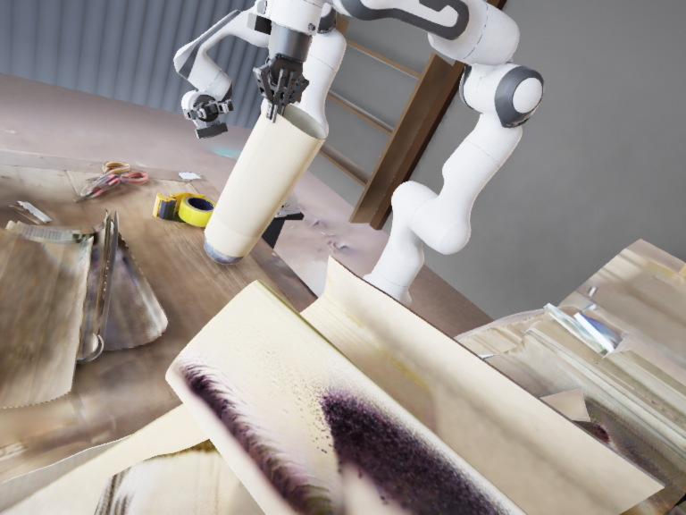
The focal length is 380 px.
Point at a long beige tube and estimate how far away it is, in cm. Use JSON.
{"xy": [246, 186], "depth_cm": 86.1}
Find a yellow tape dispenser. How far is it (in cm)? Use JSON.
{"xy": [185, 213], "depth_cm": 108.8}
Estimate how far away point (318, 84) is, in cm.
119.8
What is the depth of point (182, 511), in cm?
32.7
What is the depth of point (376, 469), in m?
0.25
